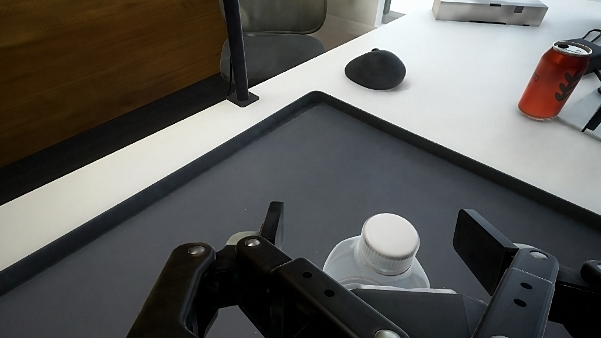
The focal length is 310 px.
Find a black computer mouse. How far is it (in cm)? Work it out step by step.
Location: (375, 67)
Endpoints: (350, 60), (404, 78)
Size in pixels = √((404 - 350)² + (78 - 60)²) = 57 px
True size ≈ 12.0 cm
Depth = focal length × true size / size in pixels = 310 × 12.0 / 57 = 65.3 cm
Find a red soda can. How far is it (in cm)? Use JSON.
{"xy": [574, 57], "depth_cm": 49.7}
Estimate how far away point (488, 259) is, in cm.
12.8
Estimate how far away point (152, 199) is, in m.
0.419
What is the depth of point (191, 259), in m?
0.101
